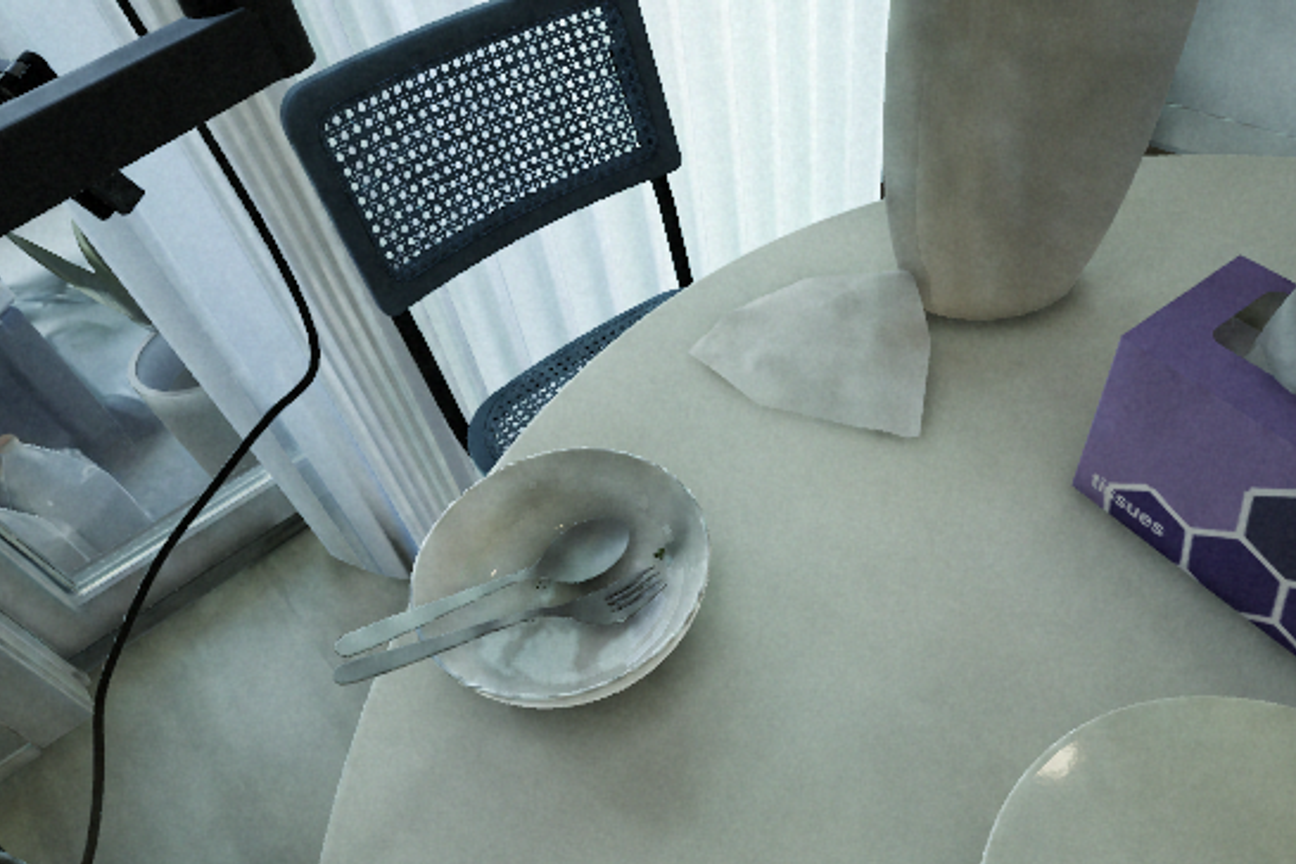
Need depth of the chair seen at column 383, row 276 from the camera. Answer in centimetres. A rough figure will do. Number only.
98
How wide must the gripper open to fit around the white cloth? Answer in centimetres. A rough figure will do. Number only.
17
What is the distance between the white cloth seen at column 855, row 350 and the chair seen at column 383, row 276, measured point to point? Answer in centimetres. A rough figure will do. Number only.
60
